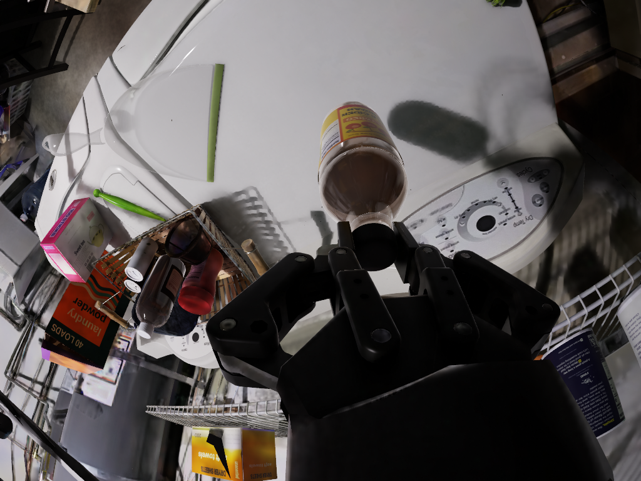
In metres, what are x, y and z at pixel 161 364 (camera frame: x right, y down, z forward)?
(-0.698, 0.547, 0.998)

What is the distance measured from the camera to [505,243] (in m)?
0.362

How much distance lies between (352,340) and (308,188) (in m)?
0.403

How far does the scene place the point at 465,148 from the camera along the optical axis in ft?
1.306

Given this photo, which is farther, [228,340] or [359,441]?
[228,340]

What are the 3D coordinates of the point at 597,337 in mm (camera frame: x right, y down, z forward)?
(576, 203, 344)

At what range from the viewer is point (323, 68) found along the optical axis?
32.8 cm

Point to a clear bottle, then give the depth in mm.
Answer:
[358,191], 164 mm

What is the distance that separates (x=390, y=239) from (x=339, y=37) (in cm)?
30.6

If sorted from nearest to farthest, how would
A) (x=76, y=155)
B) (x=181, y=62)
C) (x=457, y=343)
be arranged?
(x=457, y=343) < (x=181, y=62) < (x=76, y=155)

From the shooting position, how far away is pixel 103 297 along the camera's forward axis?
0.513 meters

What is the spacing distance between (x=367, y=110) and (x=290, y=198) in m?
0.265

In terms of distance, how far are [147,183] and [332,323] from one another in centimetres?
50.3

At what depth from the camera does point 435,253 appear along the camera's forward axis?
122 millimetres

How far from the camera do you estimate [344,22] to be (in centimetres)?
28.3

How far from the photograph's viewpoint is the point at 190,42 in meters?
0.292

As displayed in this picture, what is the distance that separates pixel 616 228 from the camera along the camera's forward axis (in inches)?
15.96

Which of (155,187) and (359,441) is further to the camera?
(155,187)
